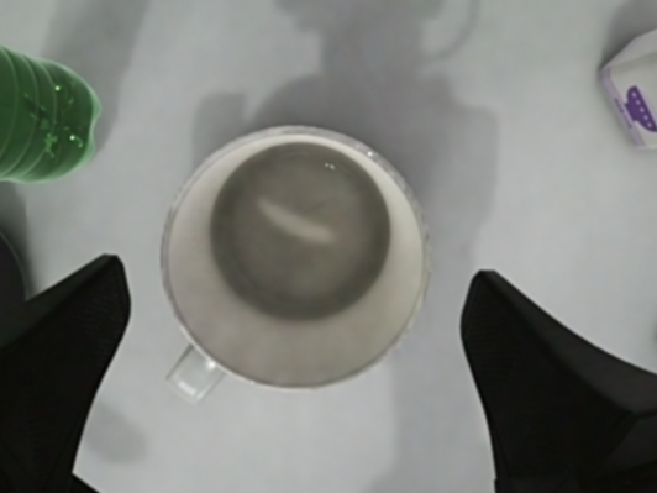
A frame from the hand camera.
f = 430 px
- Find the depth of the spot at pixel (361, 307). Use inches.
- 7.5 inches
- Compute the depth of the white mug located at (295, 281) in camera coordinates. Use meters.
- 0.212 meters
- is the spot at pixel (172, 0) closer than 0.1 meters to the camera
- no
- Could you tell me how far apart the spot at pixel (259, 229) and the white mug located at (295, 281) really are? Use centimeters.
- 3.1 centimeters
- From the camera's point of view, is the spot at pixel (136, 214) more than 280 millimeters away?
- no
